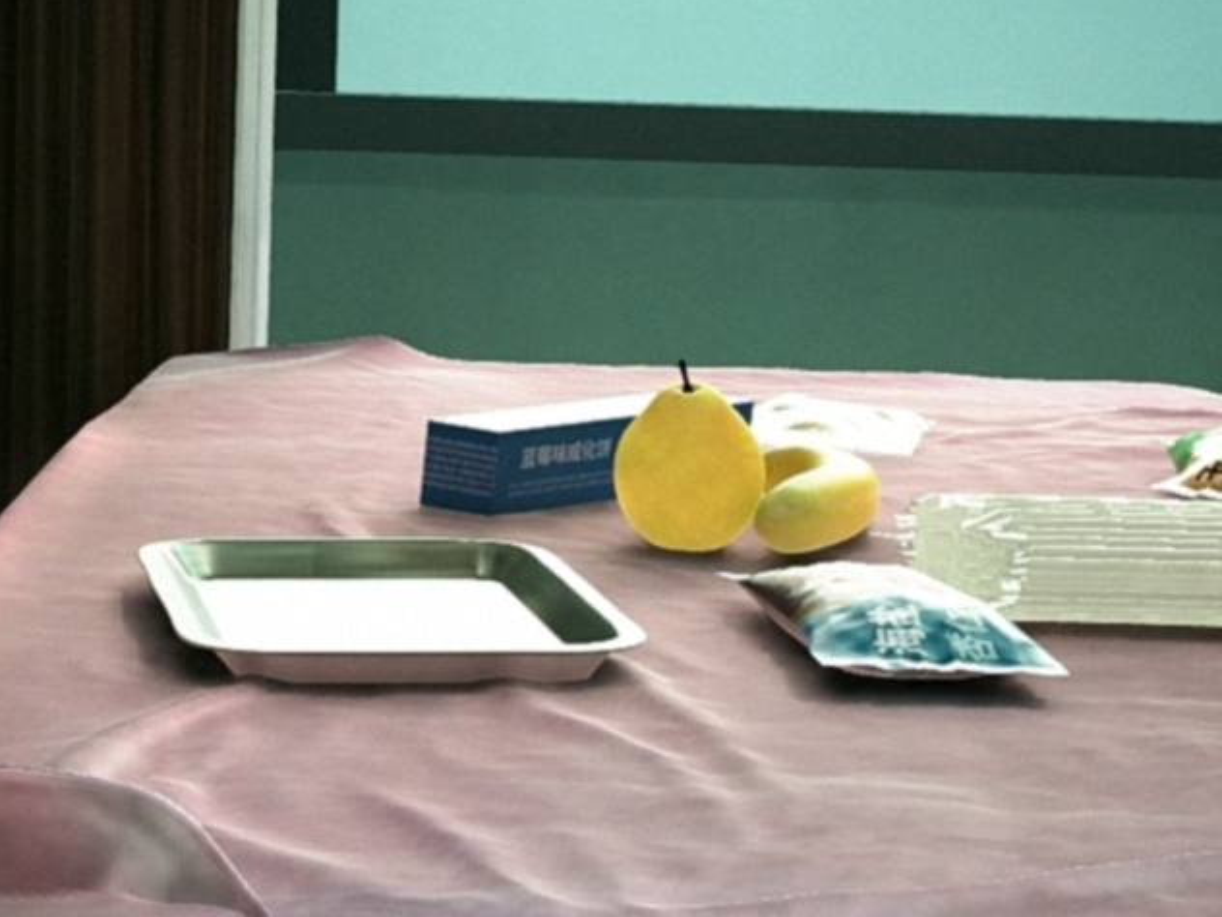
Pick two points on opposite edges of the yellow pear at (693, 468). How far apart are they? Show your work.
Real size ≈ 7.6 cm
Opposite edges: (642, 535), (737, 412)
Apparent size = √((737 - 642)² + (535 - 412)²) = 155 px
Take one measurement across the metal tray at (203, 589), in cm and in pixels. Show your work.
Real size ≈ 18.6 cm
Opposite edges: (166, 610), (618, 610)
Apparent size = 618 - 166 = 452 px
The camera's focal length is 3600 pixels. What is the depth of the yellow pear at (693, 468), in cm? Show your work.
Distance = focal length · real size / apparent size = 3600 · 7.6 / 155 = 176.5 cm
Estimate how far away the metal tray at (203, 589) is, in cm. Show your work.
Distance = focal length · real size / apparent size = 3600 · 18.6 / 452 = 148.1 cm
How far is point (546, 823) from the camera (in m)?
1.193
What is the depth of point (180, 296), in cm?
257.9
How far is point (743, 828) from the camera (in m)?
1.191
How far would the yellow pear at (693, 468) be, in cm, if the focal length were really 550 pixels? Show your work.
Distance = focal length · real size / apparent size = 550 · 7.6 / 155 = 27.0 cm
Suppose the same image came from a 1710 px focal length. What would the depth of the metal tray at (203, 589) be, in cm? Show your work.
Distance = focal length · real size / apparent size = 1710 · 18.6 / 452 = 70.4 cm
